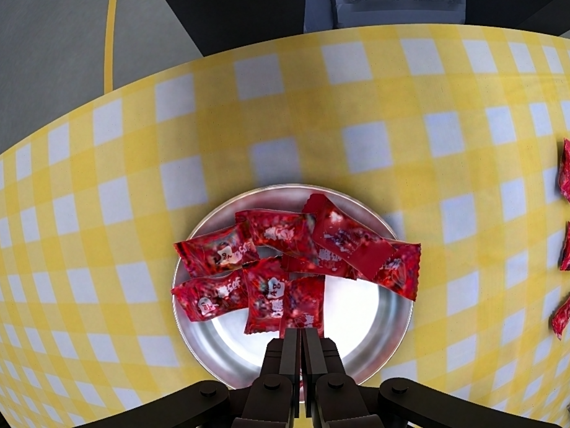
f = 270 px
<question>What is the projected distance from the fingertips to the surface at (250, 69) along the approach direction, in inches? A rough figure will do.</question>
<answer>2 inches</answer>
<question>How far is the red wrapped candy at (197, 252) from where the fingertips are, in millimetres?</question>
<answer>71 millimetres</answer>
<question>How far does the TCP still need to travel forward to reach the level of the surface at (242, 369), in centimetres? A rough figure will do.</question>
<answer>4 centimetres</answer>
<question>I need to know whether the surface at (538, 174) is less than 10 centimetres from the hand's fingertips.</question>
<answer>nope</answer>
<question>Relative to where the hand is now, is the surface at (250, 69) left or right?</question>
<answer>left</answer>
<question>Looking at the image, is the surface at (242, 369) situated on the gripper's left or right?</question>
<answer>left</answer>
